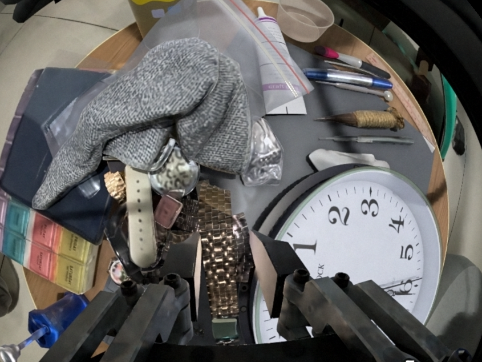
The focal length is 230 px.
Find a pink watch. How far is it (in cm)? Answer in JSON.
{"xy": [166, 218], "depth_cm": 17.3}
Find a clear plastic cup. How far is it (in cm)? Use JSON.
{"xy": [299, 19], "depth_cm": 20.6}
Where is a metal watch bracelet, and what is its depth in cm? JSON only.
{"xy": [228, 232], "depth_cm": 12.1}
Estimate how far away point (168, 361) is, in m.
0.04
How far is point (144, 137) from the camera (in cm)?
14.2
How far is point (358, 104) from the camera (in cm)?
20.5
